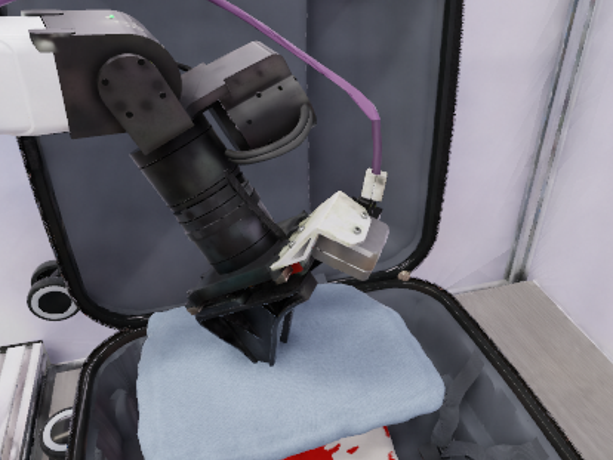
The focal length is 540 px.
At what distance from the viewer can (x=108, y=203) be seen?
1.838ft

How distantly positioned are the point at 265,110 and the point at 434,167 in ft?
1.016

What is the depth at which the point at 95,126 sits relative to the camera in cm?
32.2

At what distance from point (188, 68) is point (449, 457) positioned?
1.467ft

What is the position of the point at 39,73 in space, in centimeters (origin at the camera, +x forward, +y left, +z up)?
(29.7, 13.8, 8.2)

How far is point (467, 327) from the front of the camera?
1.996ft

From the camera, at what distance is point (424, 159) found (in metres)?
0.631

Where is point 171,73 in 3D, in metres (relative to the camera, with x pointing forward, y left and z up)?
(0.324, 0.078, 0.091)

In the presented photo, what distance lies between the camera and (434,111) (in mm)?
598

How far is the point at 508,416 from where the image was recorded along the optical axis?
530mm

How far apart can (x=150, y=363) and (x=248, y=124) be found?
22.4 centimetres

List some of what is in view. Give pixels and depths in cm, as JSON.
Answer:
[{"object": "folded light blue cloth", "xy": [236, 404], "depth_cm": 43.2}]

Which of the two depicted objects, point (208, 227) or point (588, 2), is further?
point (588, 2)

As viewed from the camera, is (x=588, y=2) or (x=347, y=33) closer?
(x=347, y=33)

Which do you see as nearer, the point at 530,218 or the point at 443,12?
the point at 443,12

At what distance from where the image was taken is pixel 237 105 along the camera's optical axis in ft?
1.206

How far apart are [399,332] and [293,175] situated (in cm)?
21.1

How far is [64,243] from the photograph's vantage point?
0.552 m
